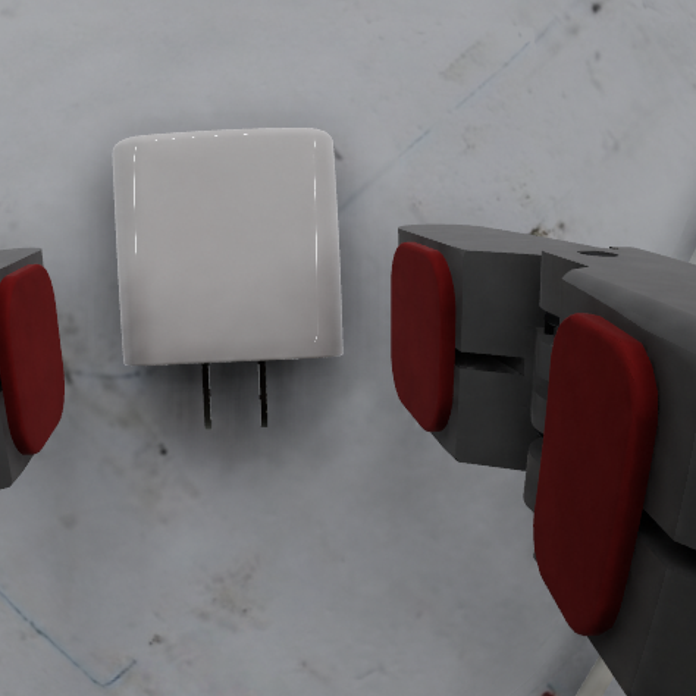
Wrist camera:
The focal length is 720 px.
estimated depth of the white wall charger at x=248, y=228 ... 14.6 centimeters.
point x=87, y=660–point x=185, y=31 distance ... 16.9 centimeters.
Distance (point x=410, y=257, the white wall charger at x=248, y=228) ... 3.8 centimeters.
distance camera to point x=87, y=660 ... 17.2 centimeters.
